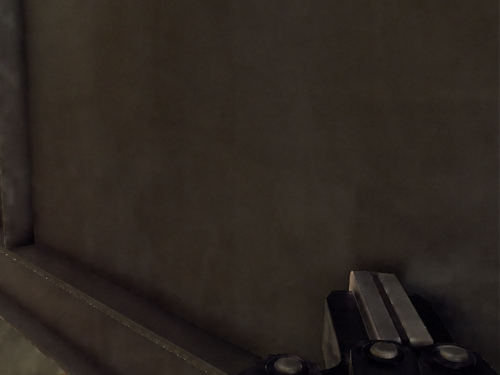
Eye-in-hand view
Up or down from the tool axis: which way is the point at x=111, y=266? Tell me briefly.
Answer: You'd move down.
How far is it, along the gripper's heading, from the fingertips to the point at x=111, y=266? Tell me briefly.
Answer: About 0.12 meters.
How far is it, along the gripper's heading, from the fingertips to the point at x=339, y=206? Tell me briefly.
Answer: About 0.02 meters.
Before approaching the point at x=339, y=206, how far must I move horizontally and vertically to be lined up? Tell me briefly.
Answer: 0.00 meters to the left and 0.02 meters up.
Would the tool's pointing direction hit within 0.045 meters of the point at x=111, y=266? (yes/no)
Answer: No.
